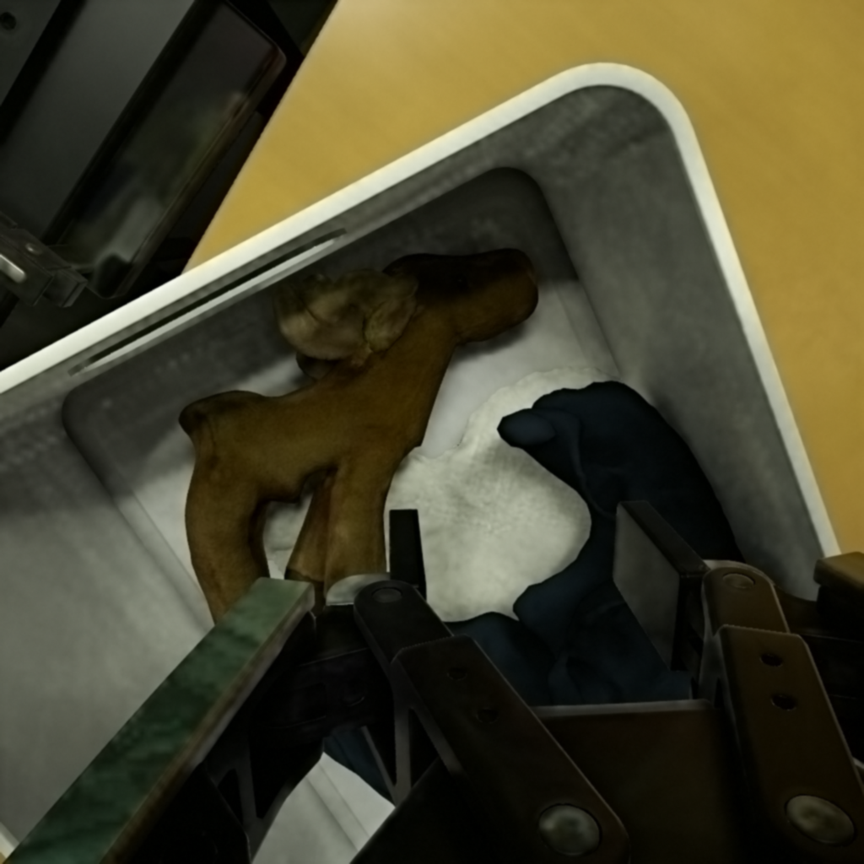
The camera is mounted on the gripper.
**Looking at the image, how far left or right of the fingertips is the surface at (305,817)?**
left: 8.5 centimetres

**does the tool need to go right to center on the brown plush animal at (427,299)
True or false?**
false

**Relative to my gripper, is the surface at (594,22) on the left or the right?**
right

